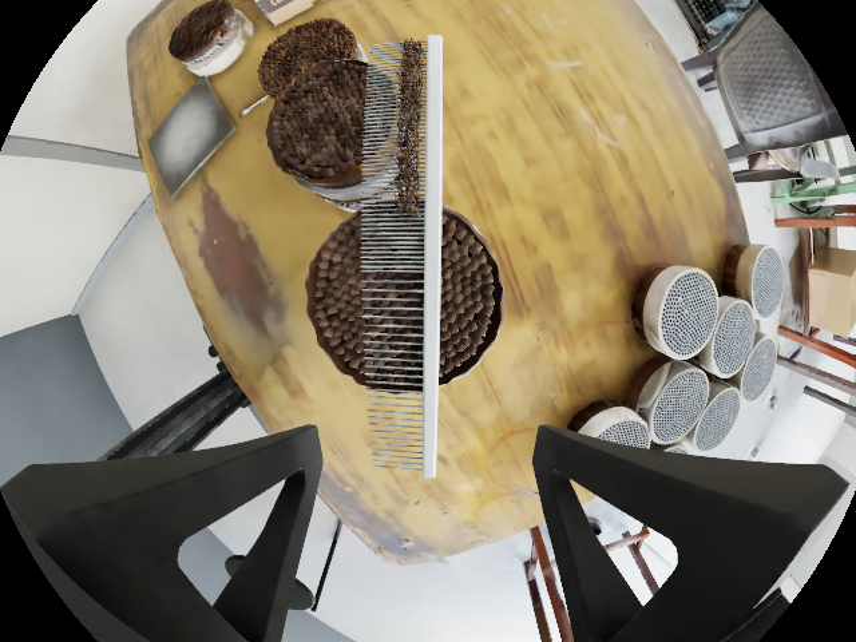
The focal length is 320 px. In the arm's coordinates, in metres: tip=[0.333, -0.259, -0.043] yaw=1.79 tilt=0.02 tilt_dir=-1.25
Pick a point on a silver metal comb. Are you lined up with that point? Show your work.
Silver metal comb: pixel (434, 194)
Where the gripper would land: (429, 392)
Offset right in the picture ≈ 0.002 m
Offset up in the picture ≈ 0.074 m
Picture right, in the arm's axes = (cos(yaw), sin(yaw)) = (cos(1.79), sin(1.79)) = (-0.217, 0.976)
Picture up, in the arm's axes = (-sin(yaw), cos(yaw)) = (-0.976, -0.217)
Move = offset right × picture right + offset up × picture up = 0.002 × (-0.217, 0.976) + 0.074 × (-0.976, -0.217) = (-0.073, -0.014) m
Goal = tip + move = (0.333, -0.259) + (-0.073, -0.014) = (0.260, -0.273) m
Distance to move = √((-0.073)² + (-0.014)²) = 0.074 m
Lined up (within 0.02 m)? 0.074 ≥ 0.02, so no
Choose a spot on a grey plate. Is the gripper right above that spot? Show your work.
Grey plate: pixel (209, 131)
Where the gripper would land: (429, 392)
Offset right in the picture ≈ -0.219 m
Offset up in the picture ≈ 0.190 m
Picture right, in the arm's axes = (cos(yaw), sin(yaw)) = (cos(1.79), sin(1.79)) = (-0.217, 0.976)
Picture up, in the arm's axes = (-sin(yaw), cos(yaw)) = (-0.976, -0.217)
Move = offset right × picture right + offset up × picture up = -0.219 × (-0.217, 0.976) + 0.190 × (-0.976, -0.217) = (-0.138, -0.255) m
Goal = tip + move = (0.333, -0.259) + (-0.138, -0.255) = (0.195, -0.514) m
Distance to move = √((-0.138)² + (-0.255)²) = 0.290 m
Lined up (within 0.02 m)? 0.290 ≥ 0.02, so no
